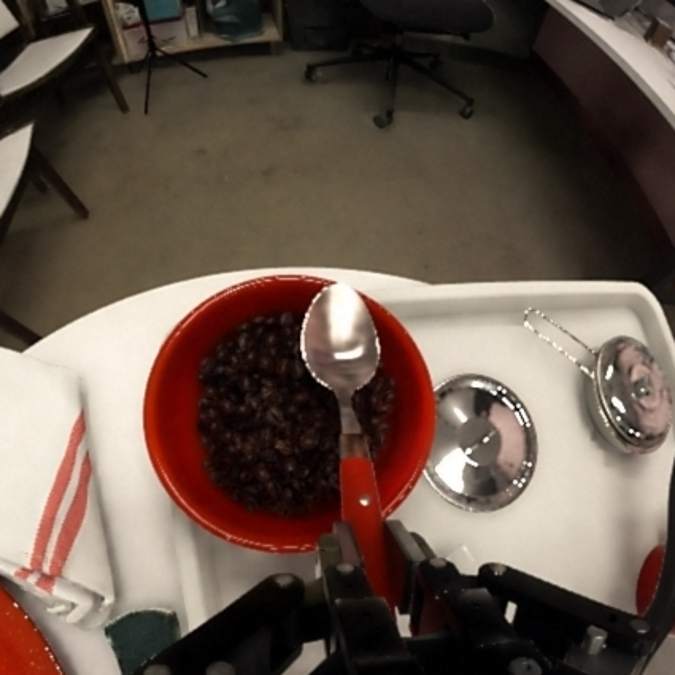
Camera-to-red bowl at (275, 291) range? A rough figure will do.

26 cm

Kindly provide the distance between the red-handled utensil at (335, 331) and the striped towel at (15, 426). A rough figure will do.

22 cm

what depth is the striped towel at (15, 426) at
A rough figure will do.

22 cm

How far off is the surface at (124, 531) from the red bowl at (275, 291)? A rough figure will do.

19 cm

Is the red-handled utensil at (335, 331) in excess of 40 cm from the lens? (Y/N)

N

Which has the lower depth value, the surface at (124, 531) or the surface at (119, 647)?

the surface at (119, 647)

